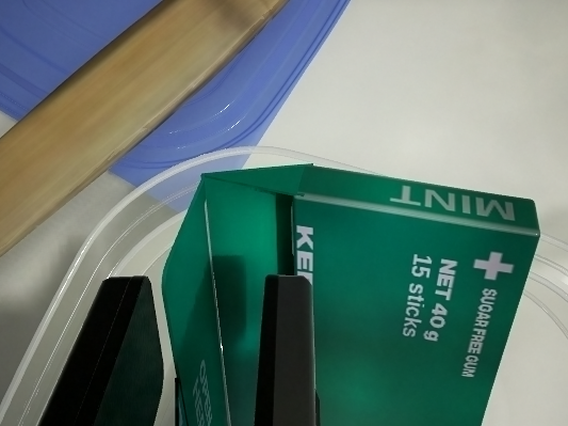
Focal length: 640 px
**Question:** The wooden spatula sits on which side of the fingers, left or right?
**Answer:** Left, judging by the image.

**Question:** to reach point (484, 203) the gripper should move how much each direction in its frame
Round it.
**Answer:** 4 cm right, 1 cm up and 2 cm forward, gripper frame.

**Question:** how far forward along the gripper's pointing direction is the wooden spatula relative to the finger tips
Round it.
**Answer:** 9 cm ahead.

